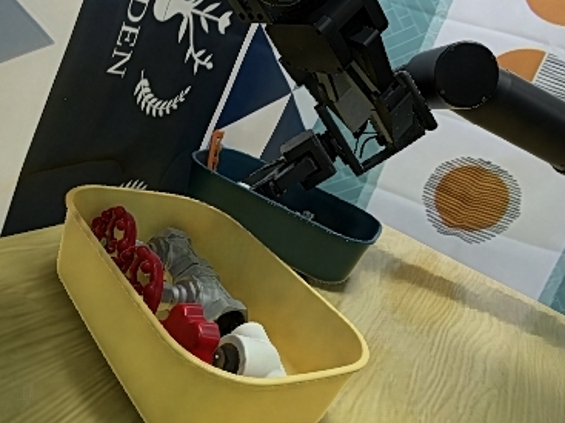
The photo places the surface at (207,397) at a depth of 309 millimeters.
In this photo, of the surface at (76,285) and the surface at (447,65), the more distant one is the surface at (447,65).
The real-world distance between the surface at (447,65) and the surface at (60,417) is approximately 537 millimeters.
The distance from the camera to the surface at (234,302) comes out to 438 millimeters.
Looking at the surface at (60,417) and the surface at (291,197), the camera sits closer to the surface at (60,417).
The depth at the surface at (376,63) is 424 millimeters.
